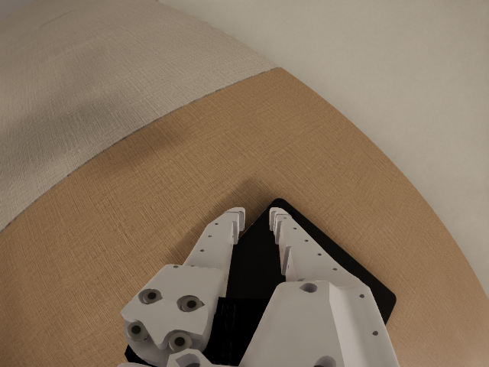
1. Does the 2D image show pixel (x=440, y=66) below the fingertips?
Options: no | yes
no
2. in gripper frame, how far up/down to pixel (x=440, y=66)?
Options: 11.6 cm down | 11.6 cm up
11.6 cm up
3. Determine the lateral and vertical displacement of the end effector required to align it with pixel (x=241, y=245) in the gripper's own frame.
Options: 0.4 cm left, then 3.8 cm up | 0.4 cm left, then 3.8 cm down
0.4 cm left, then 3.8 cm down
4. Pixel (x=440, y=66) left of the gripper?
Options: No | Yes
No
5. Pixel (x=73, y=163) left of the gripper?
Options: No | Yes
Yes
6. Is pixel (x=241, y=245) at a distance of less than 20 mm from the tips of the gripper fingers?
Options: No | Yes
No
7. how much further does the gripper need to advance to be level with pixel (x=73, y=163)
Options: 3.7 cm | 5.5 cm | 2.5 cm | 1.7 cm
5.5 cm
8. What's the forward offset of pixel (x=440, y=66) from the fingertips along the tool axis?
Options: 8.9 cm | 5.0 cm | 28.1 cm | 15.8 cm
8.9 cm
